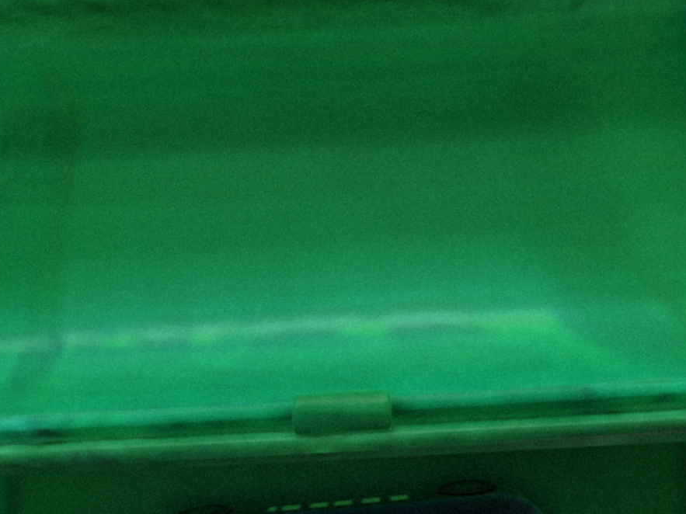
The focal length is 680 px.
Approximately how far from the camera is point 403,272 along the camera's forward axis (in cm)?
10.5

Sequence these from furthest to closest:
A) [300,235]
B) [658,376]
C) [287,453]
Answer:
[300,235] > [658,376] > [287,453]

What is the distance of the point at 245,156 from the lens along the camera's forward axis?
0.382 ft

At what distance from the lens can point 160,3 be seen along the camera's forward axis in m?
0.12

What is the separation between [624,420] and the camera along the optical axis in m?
0.07

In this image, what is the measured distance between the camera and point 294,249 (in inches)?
4.25

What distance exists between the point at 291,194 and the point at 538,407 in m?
0.06

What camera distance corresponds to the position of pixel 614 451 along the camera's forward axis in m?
0.12

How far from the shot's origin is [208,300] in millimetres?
104

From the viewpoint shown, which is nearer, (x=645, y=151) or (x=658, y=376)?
(x=658, y=376)

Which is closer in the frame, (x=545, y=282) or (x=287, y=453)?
(x=287, y=453)

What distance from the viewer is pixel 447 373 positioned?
93 millimetres

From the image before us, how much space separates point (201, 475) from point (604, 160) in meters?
0.09

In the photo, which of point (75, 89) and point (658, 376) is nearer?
point (658, 376)

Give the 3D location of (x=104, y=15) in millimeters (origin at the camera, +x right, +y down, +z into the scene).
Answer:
(-41, -41, 118)

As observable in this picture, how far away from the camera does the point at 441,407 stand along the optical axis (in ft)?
0.23

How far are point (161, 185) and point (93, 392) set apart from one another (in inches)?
1.46

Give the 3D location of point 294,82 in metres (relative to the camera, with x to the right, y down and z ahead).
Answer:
(-0.009, -0.031, 0.121)

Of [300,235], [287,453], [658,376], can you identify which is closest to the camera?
[287,453]

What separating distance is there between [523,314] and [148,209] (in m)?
0.06

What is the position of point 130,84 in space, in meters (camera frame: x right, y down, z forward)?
(-0.037, -0.030, 0.121)

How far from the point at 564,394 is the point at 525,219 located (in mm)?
44

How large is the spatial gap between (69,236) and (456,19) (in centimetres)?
7.5
